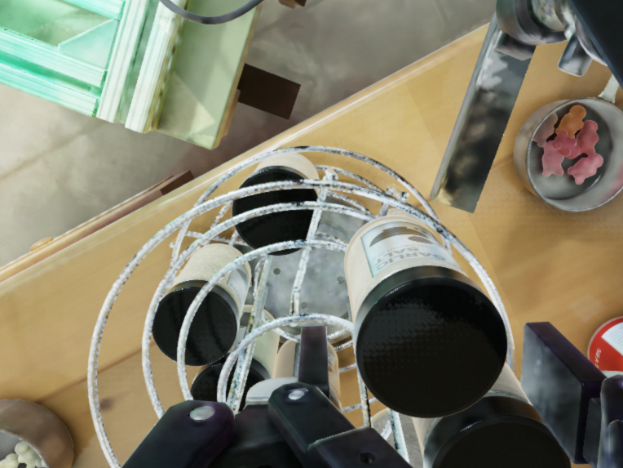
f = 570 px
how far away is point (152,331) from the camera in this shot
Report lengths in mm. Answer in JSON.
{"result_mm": 304}
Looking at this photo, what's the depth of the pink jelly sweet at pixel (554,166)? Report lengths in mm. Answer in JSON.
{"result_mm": 374}
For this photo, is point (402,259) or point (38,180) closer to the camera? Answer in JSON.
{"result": "point (402,259)"}
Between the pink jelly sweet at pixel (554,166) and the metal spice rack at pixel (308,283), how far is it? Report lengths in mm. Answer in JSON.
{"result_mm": 184}
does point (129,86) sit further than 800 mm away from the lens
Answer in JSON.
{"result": false}
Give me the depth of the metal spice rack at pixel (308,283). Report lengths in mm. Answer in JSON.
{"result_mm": 396}
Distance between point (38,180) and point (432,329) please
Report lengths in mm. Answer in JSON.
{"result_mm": 1302}
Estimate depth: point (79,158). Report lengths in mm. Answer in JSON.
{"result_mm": 1277}
